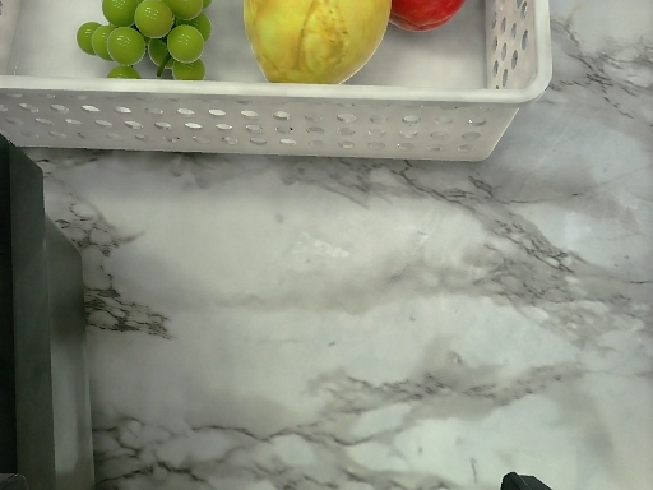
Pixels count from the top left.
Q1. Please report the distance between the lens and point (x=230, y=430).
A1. 31.3 centimetres.

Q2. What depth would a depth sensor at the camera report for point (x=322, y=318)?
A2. 32.7 centimetres.

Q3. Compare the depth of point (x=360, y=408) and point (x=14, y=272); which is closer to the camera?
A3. Point (x=14, y=272).

